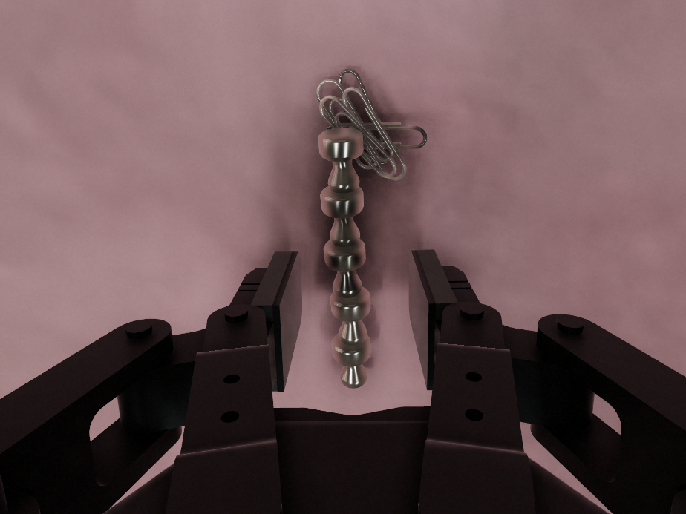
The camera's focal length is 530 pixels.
To get the tool pointing straight at the point at (341, 374), which way do I go and by how much? Give it in cm. Use signs: + is right and down. (-0.4, 3.3)
Say how far the tool tip is from the point at (343, 88). Give it in cm. 5.7
Exercise: find the lateral displacement from the fingertips to the point at (331, 123). Give it in cm. Positive means right. -0.7
